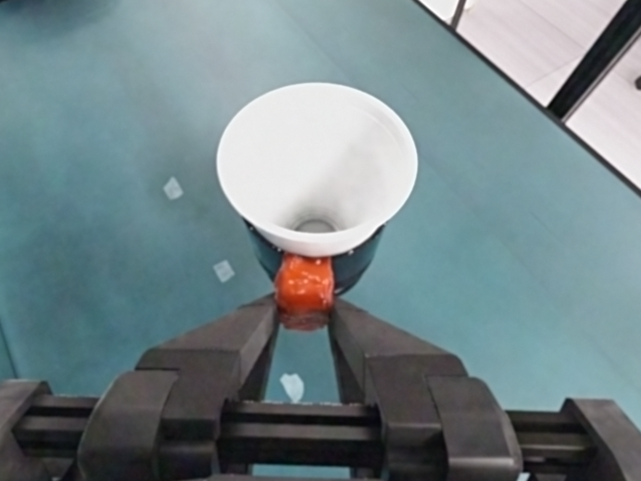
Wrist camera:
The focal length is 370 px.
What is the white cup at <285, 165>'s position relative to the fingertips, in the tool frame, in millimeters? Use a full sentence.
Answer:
For the jaws to reach the white cup at <285, 165>, they need to travel 12 millimeters left, 47 millimeters up and 55 millimeters forward.
